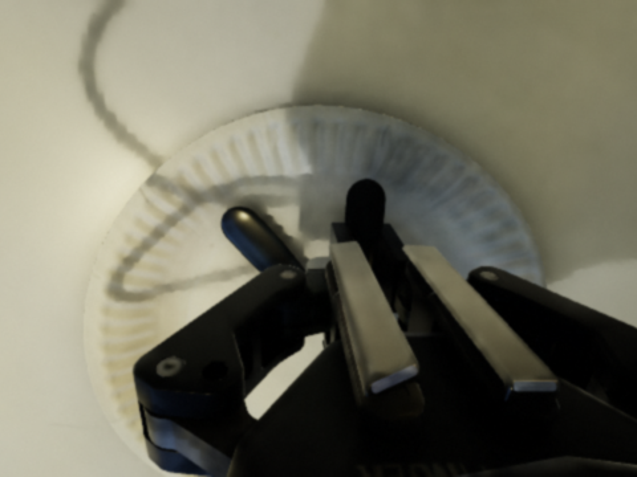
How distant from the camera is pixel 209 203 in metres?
0.18

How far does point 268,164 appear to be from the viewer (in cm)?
17.3

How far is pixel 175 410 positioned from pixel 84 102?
0.15 metres

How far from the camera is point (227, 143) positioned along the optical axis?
166 millimetres

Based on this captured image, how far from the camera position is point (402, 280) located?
133 millimetres

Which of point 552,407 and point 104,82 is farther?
point 104,82

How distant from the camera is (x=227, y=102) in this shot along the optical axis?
0.17m

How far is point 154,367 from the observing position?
80 mm

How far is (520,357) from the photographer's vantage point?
79 millimetres

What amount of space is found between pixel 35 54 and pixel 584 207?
0.863 feet

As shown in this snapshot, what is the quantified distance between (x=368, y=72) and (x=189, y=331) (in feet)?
0.45

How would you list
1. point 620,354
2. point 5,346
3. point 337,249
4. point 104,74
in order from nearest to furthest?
point 620,354 < point 337,249 < point 104,74 < point 5,346

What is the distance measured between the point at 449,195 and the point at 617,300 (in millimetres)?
125

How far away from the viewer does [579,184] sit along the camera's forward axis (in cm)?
19.9

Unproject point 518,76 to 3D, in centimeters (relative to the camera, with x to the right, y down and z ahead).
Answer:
(8.9, -7.3, 17.9)

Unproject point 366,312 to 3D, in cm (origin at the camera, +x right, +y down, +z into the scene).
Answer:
(1.1, 1.7, 9.1)

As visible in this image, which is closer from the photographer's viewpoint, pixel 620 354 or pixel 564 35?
pixel 620 354
